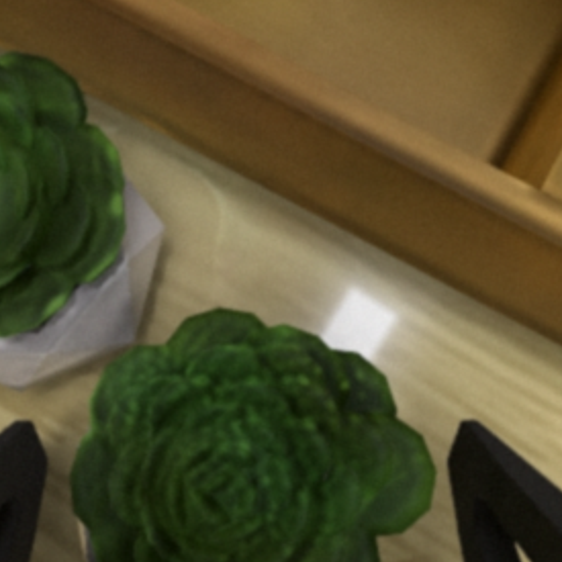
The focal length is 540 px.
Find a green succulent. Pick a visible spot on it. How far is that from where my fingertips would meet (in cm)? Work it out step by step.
Where the fingertips would meet: pixel (247, 438), depth ≈ 11.4 cm
Green succulent: pixel (252, 475), depth ≈ 9.6 cm
Forward = object depth - fingertip depth = 9.6 - 11.4 = -1.8 cm
Right of the fingertips ≈ 0.1 cm
Down from the fingertips ≈ 0.4 cm
Straight-line distance = √(forward² + right² + down²) = √((-1.8)² + 0.1² + 0.4²) = 1.8 cm
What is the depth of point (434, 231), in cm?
12.5
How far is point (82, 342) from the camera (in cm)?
12.1
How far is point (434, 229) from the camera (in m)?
0.124
